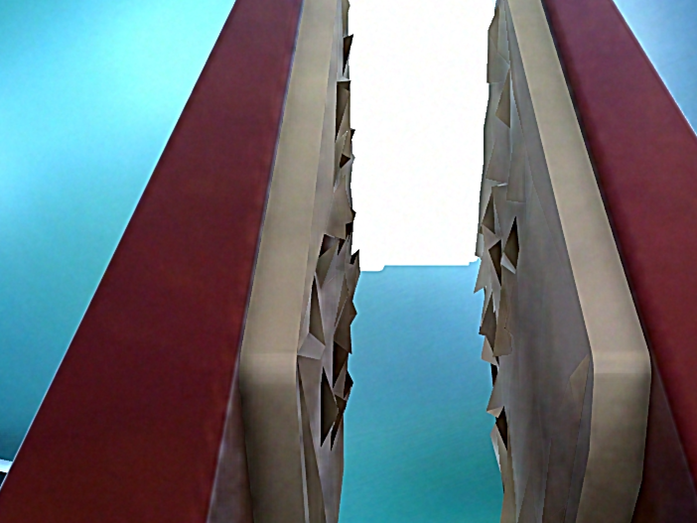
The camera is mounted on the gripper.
point-to-point distance the surface at column 97, row 79–the surface at column 353, row 100: 12.2 centimetres
Distance (the surface at column 7, row 165, the surface at column 420, row 214): 13.6 centimetres
the surface at column 7, row 165 depth value: 18.9 centimetres
Euclidean the surface at column 72, row 304–the surface at column 473, row 90: 15.6 centimetres
measured depth of the surface at column 97, row 79: 17.9 centimetres
camera-to-surface at column 72, row 304 distance: 20.7 centimetres
the surface at column 66, row 15 vs the surface at column 473, row 90 depth delta: 10.6 centimetres
